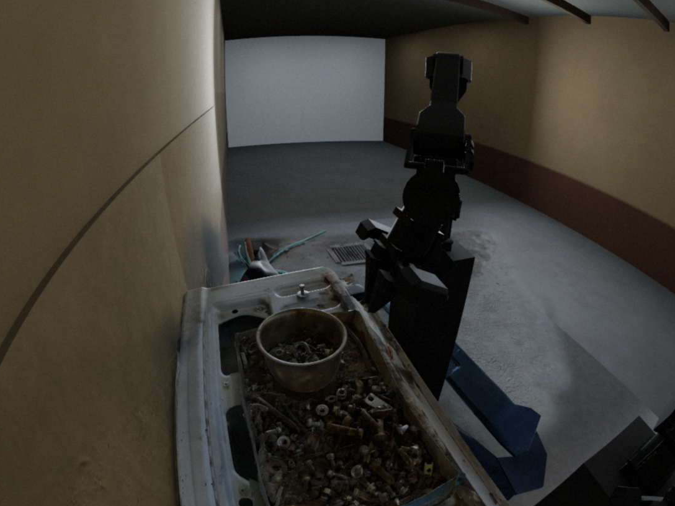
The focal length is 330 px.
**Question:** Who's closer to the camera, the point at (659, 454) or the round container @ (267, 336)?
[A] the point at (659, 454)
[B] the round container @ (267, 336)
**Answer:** A

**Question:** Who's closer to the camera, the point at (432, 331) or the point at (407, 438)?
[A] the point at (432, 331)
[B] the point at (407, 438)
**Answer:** B

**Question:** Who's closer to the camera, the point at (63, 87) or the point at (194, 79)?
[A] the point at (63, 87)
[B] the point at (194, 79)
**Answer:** A

